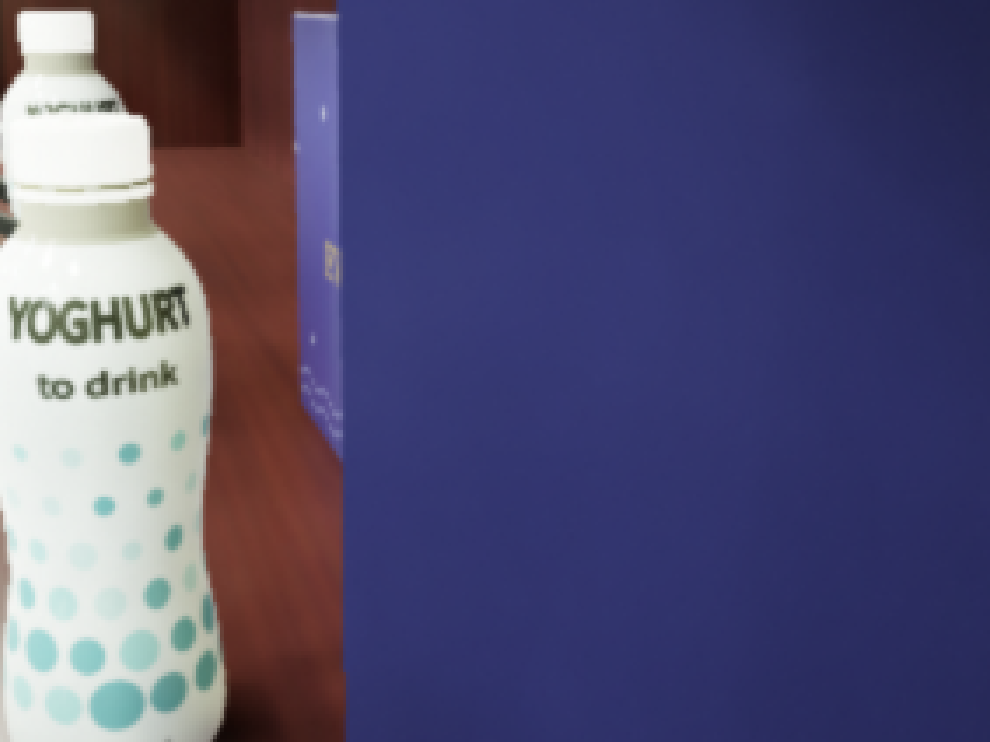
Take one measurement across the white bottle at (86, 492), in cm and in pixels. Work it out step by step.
Physical size ≈ 5.9 cm
Edges: (0, 496), (202, 488)
Size in the image = √((202 − 0)² + (496 − 488)²) = 202 px
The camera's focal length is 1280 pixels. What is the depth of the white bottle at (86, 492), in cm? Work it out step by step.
Distance from the camera = focal length × physical size ÷ size in the image = 1280 × 5.9 ÷ 202 = 37.4 cm
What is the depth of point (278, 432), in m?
0.73
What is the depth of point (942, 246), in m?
0.20
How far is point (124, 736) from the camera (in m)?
0.39
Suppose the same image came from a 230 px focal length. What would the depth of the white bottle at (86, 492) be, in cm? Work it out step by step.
Distance from the camera = focal length × physical size ÷ size in the image = 230 × 5.9 ÷ 202 = 6.7 cm
